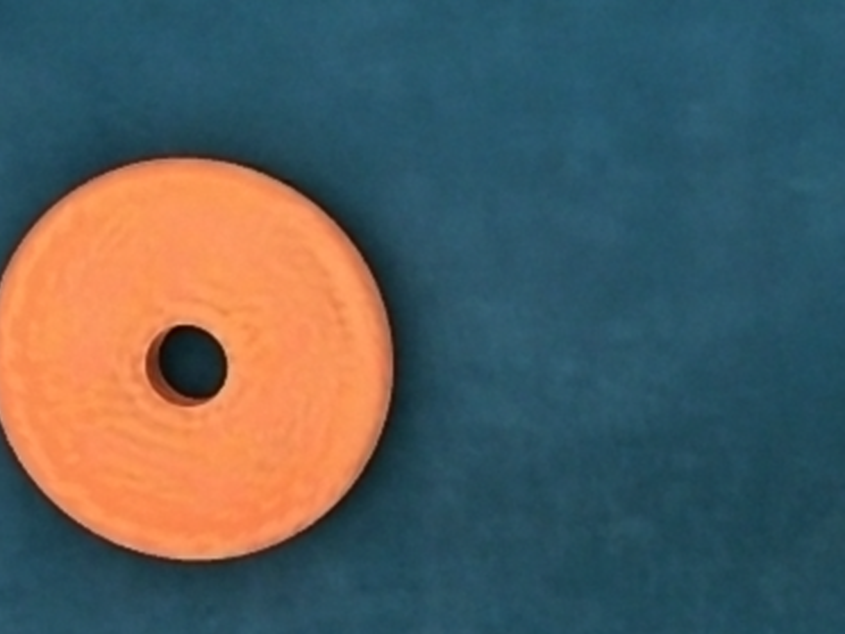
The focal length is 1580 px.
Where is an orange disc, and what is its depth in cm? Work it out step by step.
Location: (105, 407)
Edge pixels: (190, 159), (190, 559)
Size in the image = 559 - 159 = 400 px
Real size: about 8.5 cm
Depth = focal length * real size / size in the image = 1580 * 8.5 / 400 = 33.6 cm
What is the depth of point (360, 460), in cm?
34.2
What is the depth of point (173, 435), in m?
0.339
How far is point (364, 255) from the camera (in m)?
0.345
